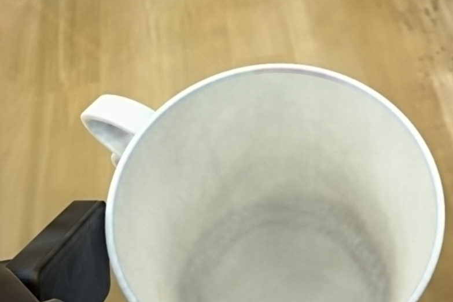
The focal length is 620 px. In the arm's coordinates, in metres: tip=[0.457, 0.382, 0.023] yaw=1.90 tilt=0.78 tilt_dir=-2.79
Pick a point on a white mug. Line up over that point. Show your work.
White mug: pixel (186, 213)
Spot straight below the gripper: (303, 291)
Gap right in the picture ≈ -0.032 m
Gap up in the picture ≈ 0.013 m
Picture right, in the arm's axes = (cos(yaw), sin(yaw)) = (cos(1.90), sin(1.90)) = (-0.323, 0.946)
Picture up, in the arm's axes = (-sin(yaw), cos(yaw)) = (-0.946, -0.323)
Move = gap right × picture right + gap up × picture up = -0.032 × (-0.323, 0.946) + 0.013 × (-0.946, -0.323) = (-0.002, -0.034) m
Target = tip + move = (0.457, 0.382) + (-0.002, -0.034) = (0.455, 0.348) m
Length of the move = √((-0.002)² + (-0.034)²) = 0.034 m
Already lined up (within 0.02 m)? 0.034 ≥ 0.02, so no
